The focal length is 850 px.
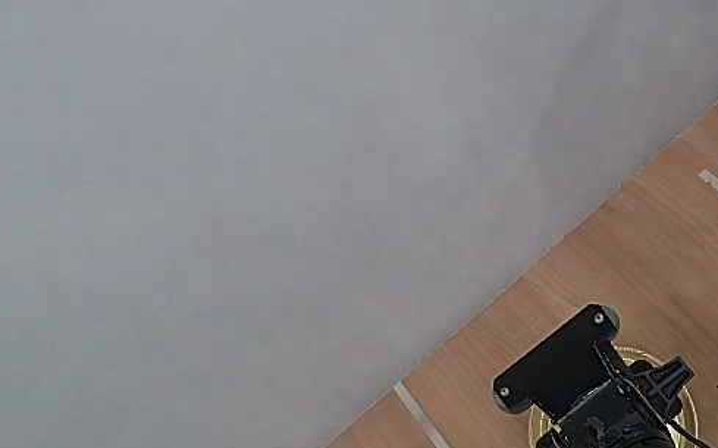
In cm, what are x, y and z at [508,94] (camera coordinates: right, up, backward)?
(14.8, 12.7, -81.9)

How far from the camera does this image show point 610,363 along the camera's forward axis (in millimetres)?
652

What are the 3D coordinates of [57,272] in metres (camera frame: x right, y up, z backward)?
(-0.231, -0.036, -0.695)

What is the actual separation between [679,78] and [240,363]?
0.58 meters

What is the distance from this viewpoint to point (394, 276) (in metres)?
0.91

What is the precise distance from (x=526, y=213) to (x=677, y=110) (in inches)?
9.11

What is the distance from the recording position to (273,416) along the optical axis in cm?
96.6

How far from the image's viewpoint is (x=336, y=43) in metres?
0.68

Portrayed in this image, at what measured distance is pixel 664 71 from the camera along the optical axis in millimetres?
922

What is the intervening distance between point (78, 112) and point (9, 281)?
6.00 inches

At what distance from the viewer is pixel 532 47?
31.25 inches

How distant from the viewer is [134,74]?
613mm

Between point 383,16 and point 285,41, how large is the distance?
87mm

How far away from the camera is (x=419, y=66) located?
738mm

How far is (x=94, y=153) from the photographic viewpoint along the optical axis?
640 mm

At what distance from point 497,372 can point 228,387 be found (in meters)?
0.31

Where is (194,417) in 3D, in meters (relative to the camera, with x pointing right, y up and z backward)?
(-0.162, -0.194, -0.898)

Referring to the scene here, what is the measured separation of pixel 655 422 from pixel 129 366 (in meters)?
0.47
